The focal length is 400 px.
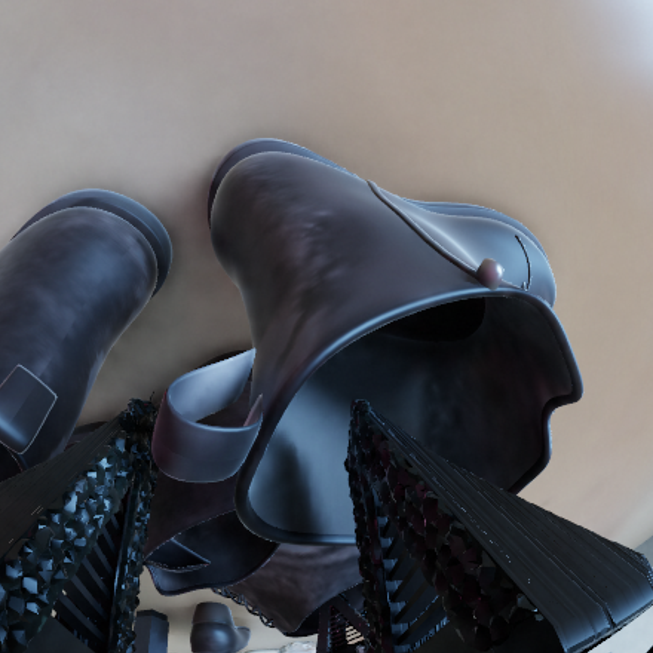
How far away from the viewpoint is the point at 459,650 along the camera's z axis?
4.1cm

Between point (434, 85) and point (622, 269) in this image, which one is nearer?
point (434, 85)

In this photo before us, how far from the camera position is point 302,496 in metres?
0.101

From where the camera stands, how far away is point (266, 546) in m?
0.215

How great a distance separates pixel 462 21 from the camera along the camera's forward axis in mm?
183

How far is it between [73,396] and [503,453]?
0.153 metres

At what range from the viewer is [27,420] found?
0.085m

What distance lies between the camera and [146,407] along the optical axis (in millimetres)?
85

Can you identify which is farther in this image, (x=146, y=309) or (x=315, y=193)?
(x=146, y=309)

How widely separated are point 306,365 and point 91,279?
0.129 m

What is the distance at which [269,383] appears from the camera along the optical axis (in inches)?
2.98

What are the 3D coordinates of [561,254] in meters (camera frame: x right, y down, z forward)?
(0.195, -0.054, 0.283)

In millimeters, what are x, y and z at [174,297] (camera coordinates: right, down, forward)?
(-97, -18, 238)

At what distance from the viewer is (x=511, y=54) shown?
0.650 feet

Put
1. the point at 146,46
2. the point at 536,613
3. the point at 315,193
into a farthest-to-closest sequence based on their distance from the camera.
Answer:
the point at 146,46 > the point at 315,193 > the point at 536,613

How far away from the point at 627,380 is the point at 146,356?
1.746ft

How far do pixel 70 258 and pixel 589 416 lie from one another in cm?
53.8

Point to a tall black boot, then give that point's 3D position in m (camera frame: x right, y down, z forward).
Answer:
(356, 248), at (0.008, -0.021, 0.104)
